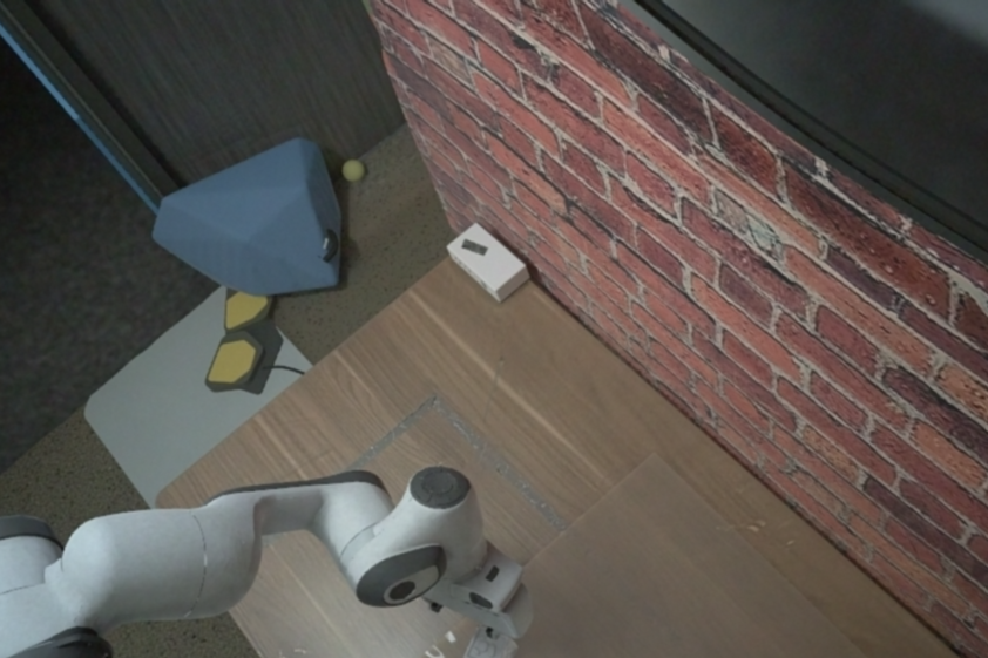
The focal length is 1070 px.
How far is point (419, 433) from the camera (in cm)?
177.2
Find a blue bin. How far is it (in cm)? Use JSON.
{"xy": [263, 218], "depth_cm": 280.1}
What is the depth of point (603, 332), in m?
1.805
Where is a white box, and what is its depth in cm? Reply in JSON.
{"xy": [487, 265], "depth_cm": 186.7}
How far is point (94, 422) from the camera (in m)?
2.968
